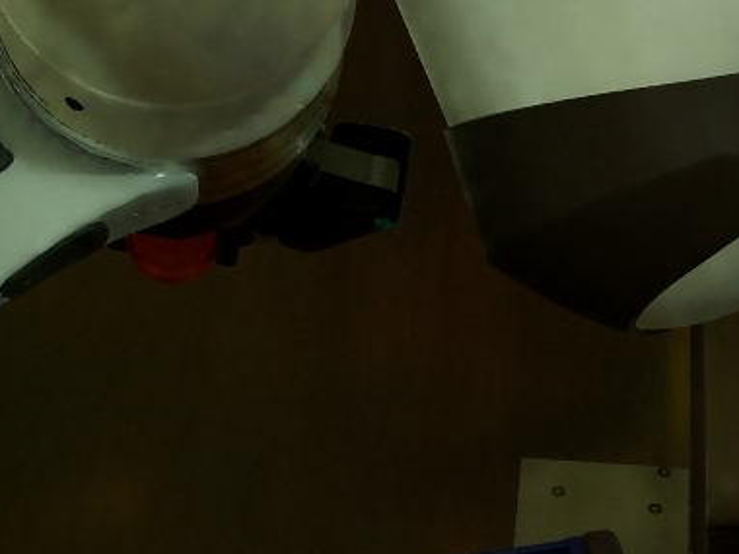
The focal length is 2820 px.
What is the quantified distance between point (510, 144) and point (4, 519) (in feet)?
1.71

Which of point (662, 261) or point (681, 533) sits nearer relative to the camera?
point (662, 261)

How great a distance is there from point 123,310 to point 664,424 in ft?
0.74

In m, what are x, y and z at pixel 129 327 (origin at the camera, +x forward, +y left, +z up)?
(1.158, 0.098, -0.021)

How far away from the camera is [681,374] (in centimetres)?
115.0

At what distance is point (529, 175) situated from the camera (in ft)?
1.95

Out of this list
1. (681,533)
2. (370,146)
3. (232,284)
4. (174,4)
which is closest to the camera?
(174,4)

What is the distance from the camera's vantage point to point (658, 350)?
1.16 meters

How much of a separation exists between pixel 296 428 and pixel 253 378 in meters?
0.03

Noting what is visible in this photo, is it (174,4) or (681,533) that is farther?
(681,533)

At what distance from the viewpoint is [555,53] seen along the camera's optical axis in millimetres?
590

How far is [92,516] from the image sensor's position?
1.08 m

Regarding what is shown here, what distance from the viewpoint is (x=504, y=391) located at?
1139 mm

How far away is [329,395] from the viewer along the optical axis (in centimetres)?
113.3

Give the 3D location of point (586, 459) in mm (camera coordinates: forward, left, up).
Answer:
(1112, -85, -72)

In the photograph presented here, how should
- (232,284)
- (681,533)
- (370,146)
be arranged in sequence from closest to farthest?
(370,146)
(681,533)
(232,284)

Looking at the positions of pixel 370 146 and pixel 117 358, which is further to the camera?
pixel 117 358

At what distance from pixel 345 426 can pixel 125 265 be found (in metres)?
0.13

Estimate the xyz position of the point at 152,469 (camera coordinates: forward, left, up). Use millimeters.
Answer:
(1099, 84, -75)

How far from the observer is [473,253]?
47.23 inches

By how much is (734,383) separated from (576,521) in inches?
21.42

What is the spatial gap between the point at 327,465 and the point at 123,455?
80 mm

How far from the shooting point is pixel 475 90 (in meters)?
0.61
